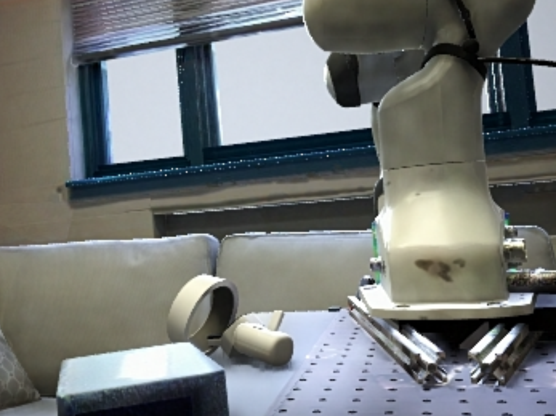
Is the pale blue-grey box at pixel (162, 389) or the point at (393, 296) the nearer one? Answer: The pale blue-grey box at pixel (162, 389) sits closer.
What margin of depth does the point at (502, 12) have over the point at (201, 359)? Answer: Around 159 mm, I think.
Find the distance between the point at (502, 12) and the pale blue-grey box at pixel (162, 389). Answer: They're about 507 mm apart.
